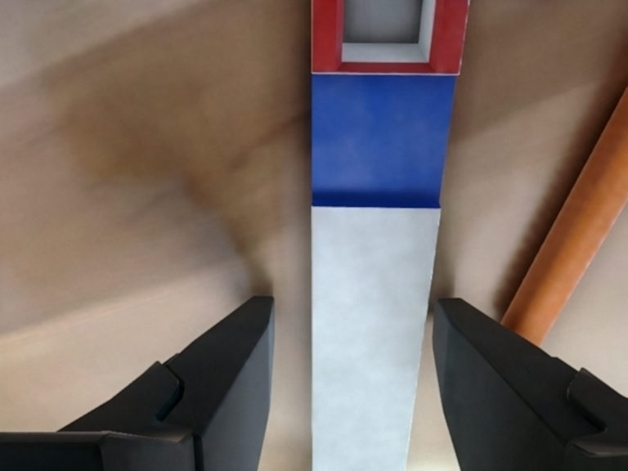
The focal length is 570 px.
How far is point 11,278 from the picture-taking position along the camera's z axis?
0.363ft

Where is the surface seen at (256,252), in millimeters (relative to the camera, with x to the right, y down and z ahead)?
(-11, 3, 106)

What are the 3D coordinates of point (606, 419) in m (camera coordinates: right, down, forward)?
(0.032, 0.020, 0.063)

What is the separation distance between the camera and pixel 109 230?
0.104m

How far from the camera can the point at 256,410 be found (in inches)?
3.47

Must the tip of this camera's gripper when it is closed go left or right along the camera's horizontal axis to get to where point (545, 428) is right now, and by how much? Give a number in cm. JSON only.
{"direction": "right", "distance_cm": 1.8}

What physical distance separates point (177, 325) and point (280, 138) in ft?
0.152

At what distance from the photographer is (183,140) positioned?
94 millimetres

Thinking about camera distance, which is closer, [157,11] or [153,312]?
[157,11]

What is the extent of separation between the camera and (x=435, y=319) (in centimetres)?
10.8

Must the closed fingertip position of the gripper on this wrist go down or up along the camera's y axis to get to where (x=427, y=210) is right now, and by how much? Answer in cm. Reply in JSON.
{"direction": "up", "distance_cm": 2.1}

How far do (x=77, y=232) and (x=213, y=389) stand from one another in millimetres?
51

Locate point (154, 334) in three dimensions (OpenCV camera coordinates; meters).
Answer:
(-0.033, 0.020, 0.117)

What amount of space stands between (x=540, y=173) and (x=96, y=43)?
2.92 inches

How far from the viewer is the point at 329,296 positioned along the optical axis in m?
0.088

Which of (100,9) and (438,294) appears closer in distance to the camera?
(100,9)

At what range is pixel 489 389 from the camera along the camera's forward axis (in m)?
0.079

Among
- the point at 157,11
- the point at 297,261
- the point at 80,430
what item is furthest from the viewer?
the point at 297,261

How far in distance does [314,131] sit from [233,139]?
0.076ft

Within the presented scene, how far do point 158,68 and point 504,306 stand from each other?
7.7 cm

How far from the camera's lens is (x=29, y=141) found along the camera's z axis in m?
0.095

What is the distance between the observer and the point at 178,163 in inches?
3.81

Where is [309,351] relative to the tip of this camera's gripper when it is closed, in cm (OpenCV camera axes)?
(-0.9, 0.7, 0.6)

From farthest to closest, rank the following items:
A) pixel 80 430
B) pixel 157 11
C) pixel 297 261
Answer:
pixel 297 261
pixel 157 11
pixel 80 430

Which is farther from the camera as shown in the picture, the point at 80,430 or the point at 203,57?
the point at 203,57

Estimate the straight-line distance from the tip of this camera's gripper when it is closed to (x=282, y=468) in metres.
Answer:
0.051

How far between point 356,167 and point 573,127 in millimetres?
39
